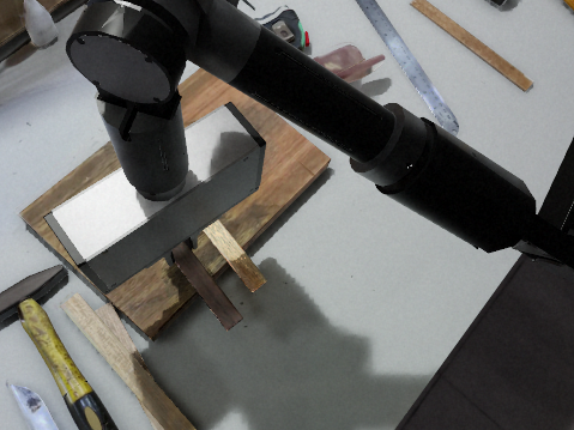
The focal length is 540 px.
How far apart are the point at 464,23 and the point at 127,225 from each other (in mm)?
601

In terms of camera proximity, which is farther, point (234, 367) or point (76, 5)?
point (76, 5)

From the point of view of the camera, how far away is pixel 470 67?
724 millimetres

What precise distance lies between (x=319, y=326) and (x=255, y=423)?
117 mm

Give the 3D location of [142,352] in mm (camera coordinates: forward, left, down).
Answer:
(545, 148, 140)

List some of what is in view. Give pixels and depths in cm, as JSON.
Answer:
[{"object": "yellow handled hammer", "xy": [83, 401], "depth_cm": 50.0}, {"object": "white tapered bottle", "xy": [38, 23], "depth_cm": 62.7}, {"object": "steel ruler", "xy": [381, 20], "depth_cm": 73.3}]

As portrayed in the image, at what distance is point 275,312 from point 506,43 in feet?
1.631

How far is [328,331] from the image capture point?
57.5cm

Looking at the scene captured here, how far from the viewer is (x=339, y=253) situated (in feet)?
1.993

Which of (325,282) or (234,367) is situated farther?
(325,282)

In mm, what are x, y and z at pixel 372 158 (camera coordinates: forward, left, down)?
(310, -49, -33)

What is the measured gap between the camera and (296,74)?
0.902 feet

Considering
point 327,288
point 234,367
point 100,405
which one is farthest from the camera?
point 327,288

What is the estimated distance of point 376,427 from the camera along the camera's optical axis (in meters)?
0.545

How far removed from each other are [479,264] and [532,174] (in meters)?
0.146

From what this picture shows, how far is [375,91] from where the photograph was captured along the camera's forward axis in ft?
2.273

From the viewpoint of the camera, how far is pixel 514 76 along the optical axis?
28.39 inches

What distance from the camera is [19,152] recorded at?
60.7cm
